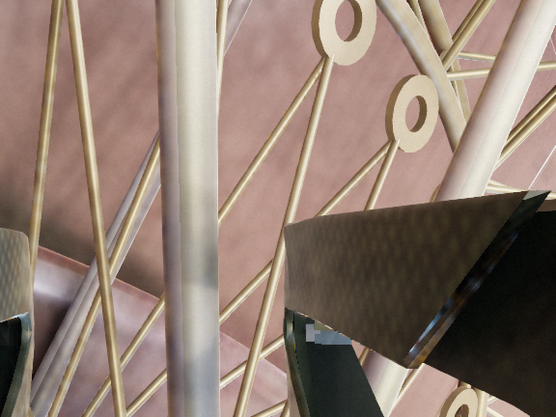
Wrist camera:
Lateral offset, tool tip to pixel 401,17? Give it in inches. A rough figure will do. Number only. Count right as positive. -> +2
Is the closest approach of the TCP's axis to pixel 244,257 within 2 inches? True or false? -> False.
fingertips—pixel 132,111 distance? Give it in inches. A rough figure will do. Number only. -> 6
